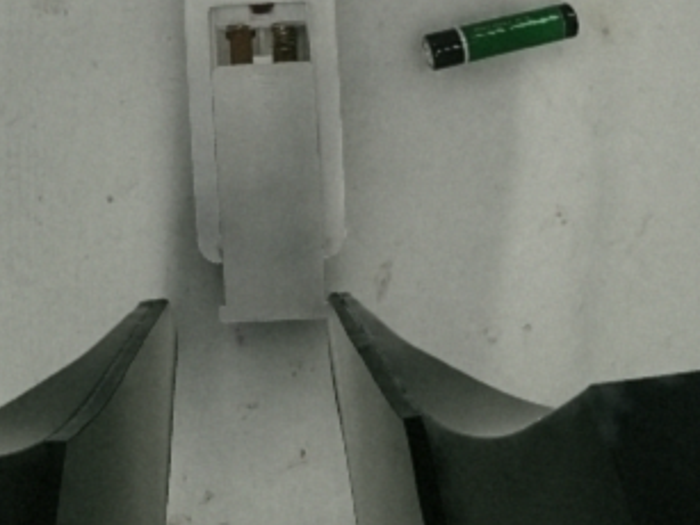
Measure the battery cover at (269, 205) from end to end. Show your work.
Real span ≈ 6.3 cm
Edge pixels: (265, 55), (273, 319)
Apparent span = √((273 - 265)² + (319 - 55)²) = 264 px
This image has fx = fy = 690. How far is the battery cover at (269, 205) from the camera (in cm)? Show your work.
Depth = focal length × real span / apparent span = 690 × 6.3 / 264 = 16.5 cm
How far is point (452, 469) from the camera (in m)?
0.067
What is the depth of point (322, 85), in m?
0.155
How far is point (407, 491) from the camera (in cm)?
7.9
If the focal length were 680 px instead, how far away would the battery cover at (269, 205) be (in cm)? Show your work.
Depth = focal length × real span / apparent span = 680 × 6.3 / 264 = 16.2 cm
